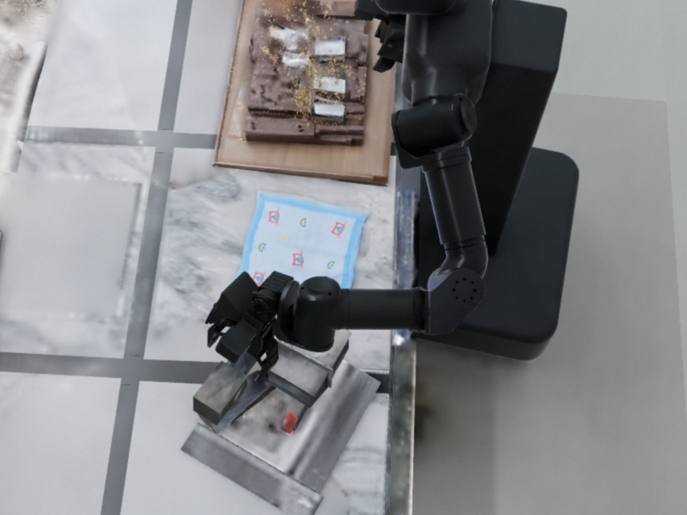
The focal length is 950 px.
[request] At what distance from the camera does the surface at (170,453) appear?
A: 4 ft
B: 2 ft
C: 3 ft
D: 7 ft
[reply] D: 7 ft
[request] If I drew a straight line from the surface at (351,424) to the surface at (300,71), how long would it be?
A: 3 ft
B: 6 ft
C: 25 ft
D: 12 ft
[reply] A: 3 ft
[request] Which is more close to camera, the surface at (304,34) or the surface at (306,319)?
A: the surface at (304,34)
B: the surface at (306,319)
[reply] B: the surface at (306,319)
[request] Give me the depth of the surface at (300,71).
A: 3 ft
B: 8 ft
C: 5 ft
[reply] B: 8 ft
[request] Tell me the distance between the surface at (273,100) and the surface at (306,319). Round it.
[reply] 3 ft
